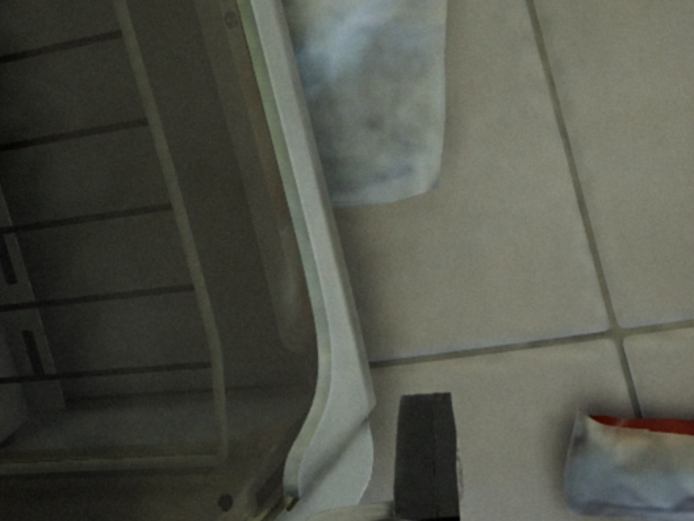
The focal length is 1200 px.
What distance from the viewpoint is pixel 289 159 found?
11.87 inches

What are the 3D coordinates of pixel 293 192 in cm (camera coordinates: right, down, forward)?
(-1.3, -1.7, 30.4)

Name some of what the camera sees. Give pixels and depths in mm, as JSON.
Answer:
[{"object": "sauce packet", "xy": [688, 454], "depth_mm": 321}]

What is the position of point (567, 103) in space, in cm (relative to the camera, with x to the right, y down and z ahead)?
(5.8, -4.1, 31.1)

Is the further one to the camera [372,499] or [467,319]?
[372,499]

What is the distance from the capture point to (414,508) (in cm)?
13.2

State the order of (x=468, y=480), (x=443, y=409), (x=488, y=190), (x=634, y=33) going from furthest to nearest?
(x=468, y=480), (x=488, y=190), (x=634, y=33), (x=443, y=409)

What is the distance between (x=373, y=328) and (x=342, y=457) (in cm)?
4.8

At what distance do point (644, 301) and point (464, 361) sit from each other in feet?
0.186

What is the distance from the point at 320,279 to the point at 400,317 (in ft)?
0.160

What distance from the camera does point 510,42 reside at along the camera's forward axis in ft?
1.023

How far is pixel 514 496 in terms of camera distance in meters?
0.356

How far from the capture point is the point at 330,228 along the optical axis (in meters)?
0.320

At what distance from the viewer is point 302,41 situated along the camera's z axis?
12.69 inches

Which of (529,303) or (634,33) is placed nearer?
(634,33)

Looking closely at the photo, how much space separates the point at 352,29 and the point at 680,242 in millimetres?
103

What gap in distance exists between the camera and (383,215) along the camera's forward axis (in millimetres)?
343

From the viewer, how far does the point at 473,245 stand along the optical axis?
13.19 inches
